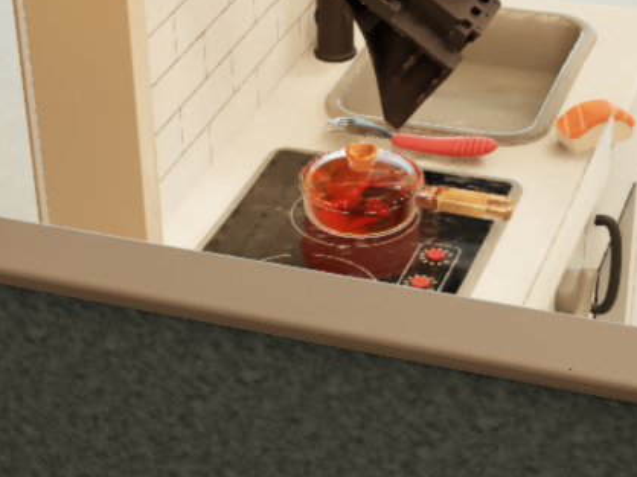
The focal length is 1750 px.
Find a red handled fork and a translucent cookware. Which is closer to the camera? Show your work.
Red handled fork: pixel (352, 125), depth ≈ 134.6 cm
Translucent cookware: pixel (348, 182), depth ≈ 121.4 cm
Depths: 121.4 < 134.6
Answer: translucent cookware
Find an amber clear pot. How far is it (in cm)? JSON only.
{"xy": [491, 208], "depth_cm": 119.5}
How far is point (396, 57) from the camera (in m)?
1.14
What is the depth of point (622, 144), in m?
1.43
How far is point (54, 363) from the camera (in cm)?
82.1
